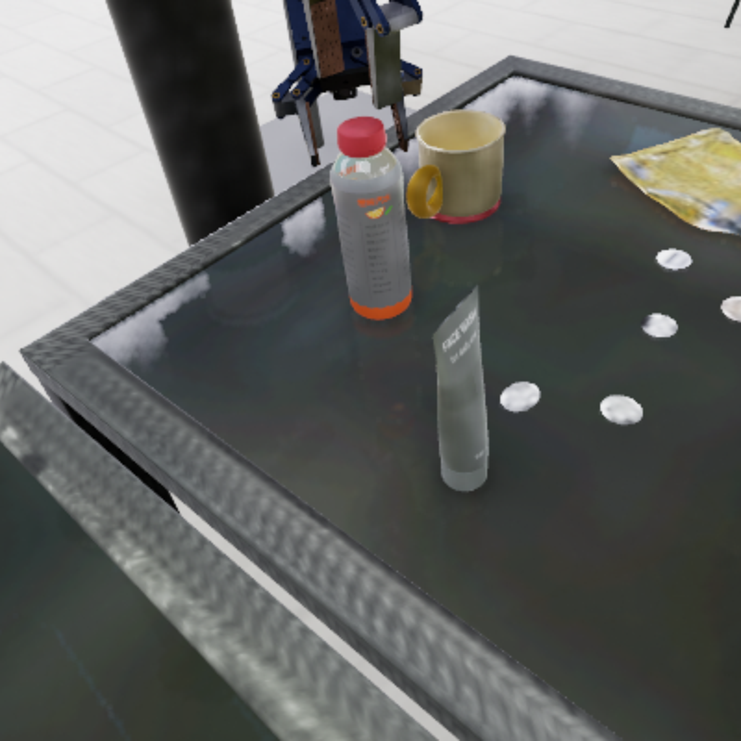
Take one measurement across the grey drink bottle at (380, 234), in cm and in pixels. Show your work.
Real span ≈ 5.7 cm
Edge pixels: (341, 239), (407, 231)
Apparent span = √((407 - 341)² + (239 - 231)²) = 66 px
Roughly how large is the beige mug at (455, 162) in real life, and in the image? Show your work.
Real span ≈ 11.9 cm
Edge pixels: (452, 216), (458, 109)
Apparent span = √((458 - 452)² + (216 - 109)²) = 107 px
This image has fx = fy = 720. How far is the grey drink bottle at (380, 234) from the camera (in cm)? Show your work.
Distance = focal length × real span / apparent span = 720 × 5.7 / 66 = 62.2 cm
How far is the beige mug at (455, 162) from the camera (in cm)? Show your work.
Distance = focal length × real span / apparent span = 720 × 11.9 / 107 = 80.1 cm
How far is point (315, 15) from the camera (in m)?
0.527
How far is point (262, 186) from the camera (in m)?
1.108
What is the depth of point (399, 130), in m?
0.646
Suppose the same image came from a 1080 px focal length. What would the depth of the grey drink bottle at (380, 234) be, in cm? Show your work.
Distance = focal length × real span / apparent span = 1080 × 5.7 / 66 = 93.3 cm
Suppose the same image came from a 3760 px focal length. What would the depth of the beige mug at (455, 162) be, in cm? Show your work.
Distance = focal length × real span / apparent span = 3760 × 11.9 / 107 = 418.2 cm
